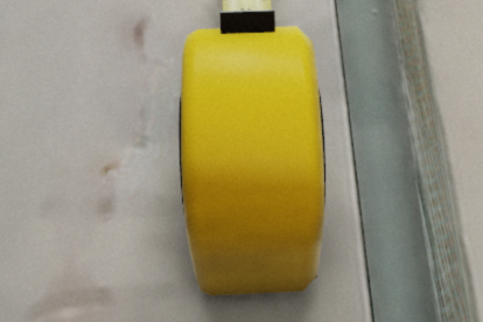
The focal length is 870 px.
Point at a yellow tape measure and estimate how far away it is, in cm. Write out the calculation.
Pixel: (275, 99)
Edge pixels: (180, 89), (318, 84)
Size in the image = sqrt((318 - 180)^2 + (89 - 84)^2) = 138 px
Physical size ≈ 3.2 cm
Depth = focal length * physical size / size in the image = 870 * 3.2 / 138 = 20.2 cm
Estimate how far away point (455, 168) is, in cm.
23.2
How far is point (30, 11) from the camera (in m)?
0.277
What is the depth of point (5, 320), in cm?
22.7
